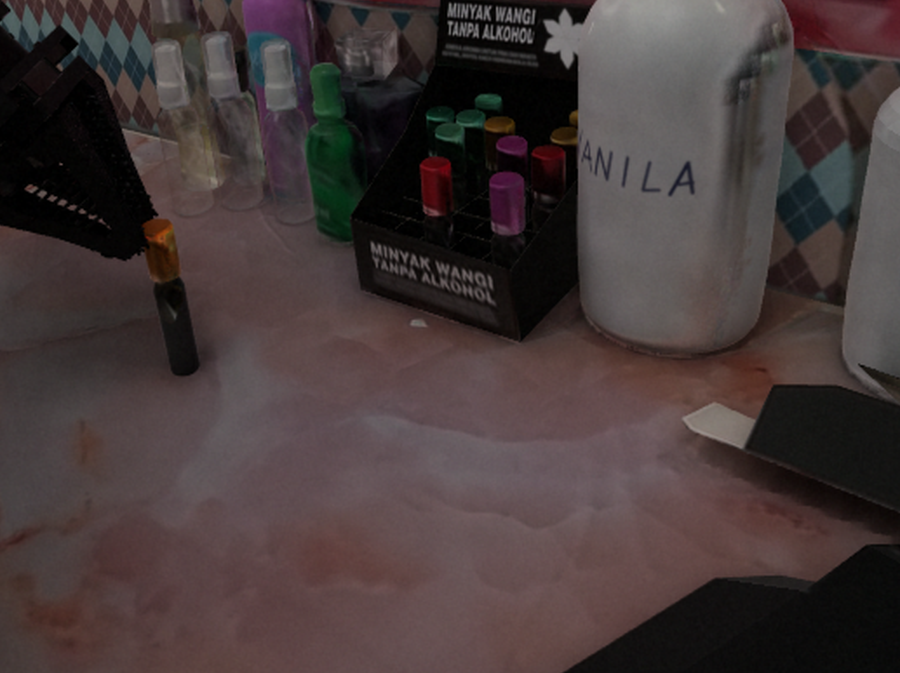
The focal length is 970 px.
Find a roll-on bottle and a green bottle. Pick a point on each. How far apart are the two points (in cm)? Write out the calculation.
Roll-on bottle: pixel (171, 327), depth ≈ 49.5 cm
Green bottle: pixel (340, 138), depth ≈ 58.5 cm
Offset across the image ≈ 13.6 cm
Depth offset = 58.5 - 49.5 = 9.0 cm
Straight-line distance = √(offset across the image² + depth offset²) = √(13.6² + 9.0²) = 16.3 cm
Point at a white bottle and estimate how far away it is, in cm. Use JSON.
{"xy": [658, 87], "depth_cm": 41.5}
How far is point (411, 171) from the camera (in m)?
0.582
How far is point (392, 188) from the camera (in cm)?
56.9
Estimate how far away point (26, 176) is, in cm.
44.1
